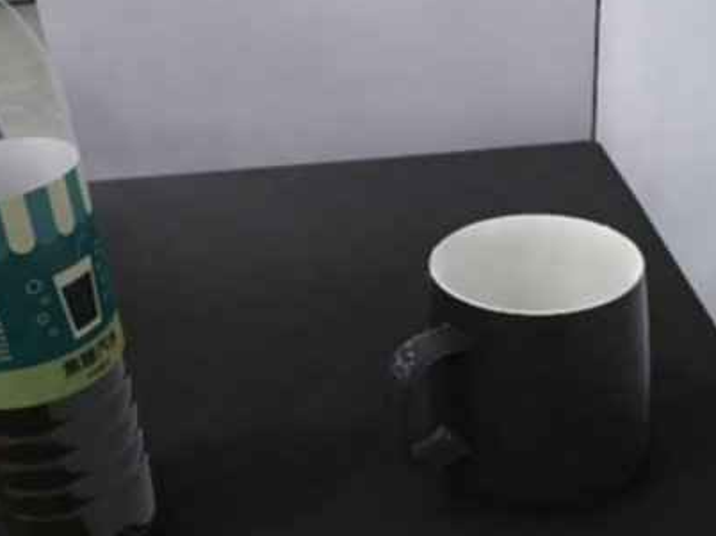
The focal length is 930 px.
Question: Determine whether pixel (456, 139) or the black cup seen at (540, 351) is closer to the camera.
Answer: the black cup seen at (540, 351)

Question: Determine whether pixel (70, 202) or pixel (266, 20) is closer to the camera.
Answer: pixel (70, 202)

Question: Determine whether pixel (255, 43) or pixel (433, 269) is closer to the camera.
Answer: pixel (433, 269)

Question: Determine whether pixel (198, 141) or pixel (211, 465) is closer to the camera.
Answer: pixel (211, 465)

